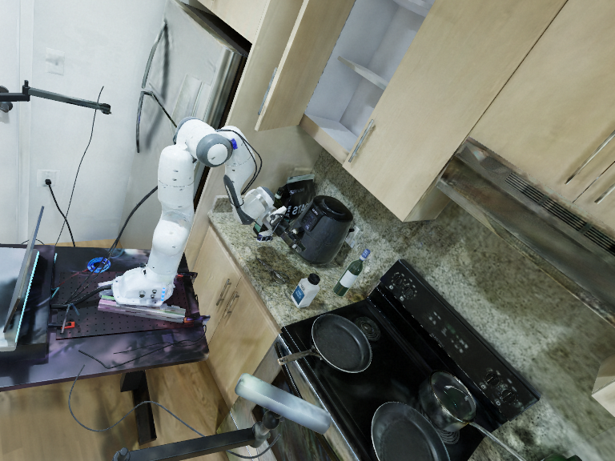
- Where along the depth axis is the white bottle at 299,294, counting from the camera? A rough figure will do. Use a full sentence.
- Along the camera's viewing axis, the white bottle at 299,294 is 1.6 m out.
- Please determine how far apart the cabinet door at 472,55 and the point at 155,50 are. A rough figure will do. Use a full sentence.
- Between the cabinet door at 472,55 and the point at 155,50, the distance is 1.6 m.
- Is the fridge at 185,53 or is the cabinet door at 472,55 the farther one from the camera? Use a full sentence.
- Ranking the fridge at 185,53 and the cabinet door at 472,55 by depth, the farther comes out as the fridge.
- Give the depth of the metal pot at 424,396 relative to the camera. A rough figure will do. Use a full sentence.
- The z-distance from the camera to the metal pot at 424,396 is 1.4 m.
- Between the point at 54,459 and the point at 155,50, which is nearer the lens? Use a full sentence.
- Of the point at 155,50 and the point at 54,459, nearest the camera position is the point at 54,459.
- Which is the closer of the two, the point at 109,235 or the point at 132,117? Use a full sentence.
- Of the point at 109,235 and the point at 132,117, the camera is closer to the point at 132,117.
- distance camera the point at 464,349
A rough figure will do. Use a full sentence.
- Relative to the camera, the point at 464,349 sits at a depth of 1.4 m.
